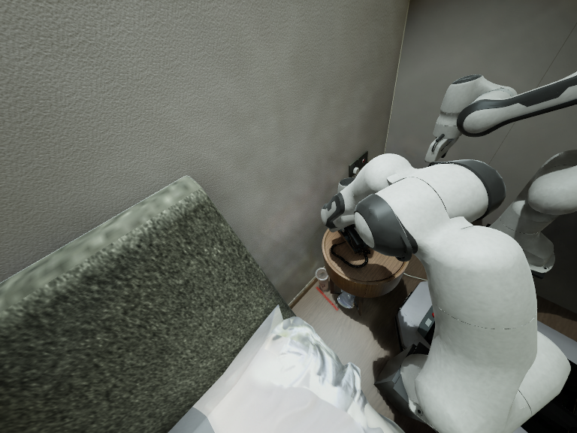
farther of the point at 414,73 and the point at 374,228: the point at 414,73
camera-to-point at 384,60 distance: 814 millimetres
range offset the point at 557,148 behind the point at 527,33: 96 millimetres
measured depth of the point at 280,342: 700 millimetres
